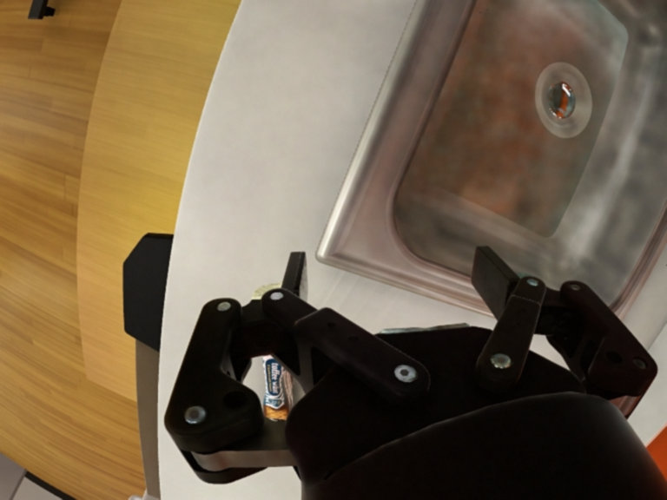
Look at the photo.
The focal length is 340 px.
How far away does the spot at pixel (119, 318) sit from the point where this was shot? Answer in cm. Roughly is fine. Write numbers in words.
One hundred thirty-one centimetres
How far away does the spot at pixel (315, 88) sit from the point where this was shot? Answer in cm. Roughly is fine. Write numbers in words.
Twenty-one centimetres
How far away does the spot at pixel (81, 259) sit from the point where this was shot? Answer in cm. Roughly is fine. Write numbers in words.
One hundred nineteen centimetres
How far away does the spot at pixel (223, 361) sit from the point where this was shot? Answer in cm. Roughly is fine. Write numbers in words.
Nine centimetres
How far away does the spot at pixel (427, 361) sit from the point where this was shot? Answer in cm. Roughly is fine. Write numbers in words.
Nine centimetres
How far away does the spot at pixel (19, 90) sit from the point where this was shot? Answer in cm. Roughly is fine. Write numbers in words.
Eighty-eight centimetres
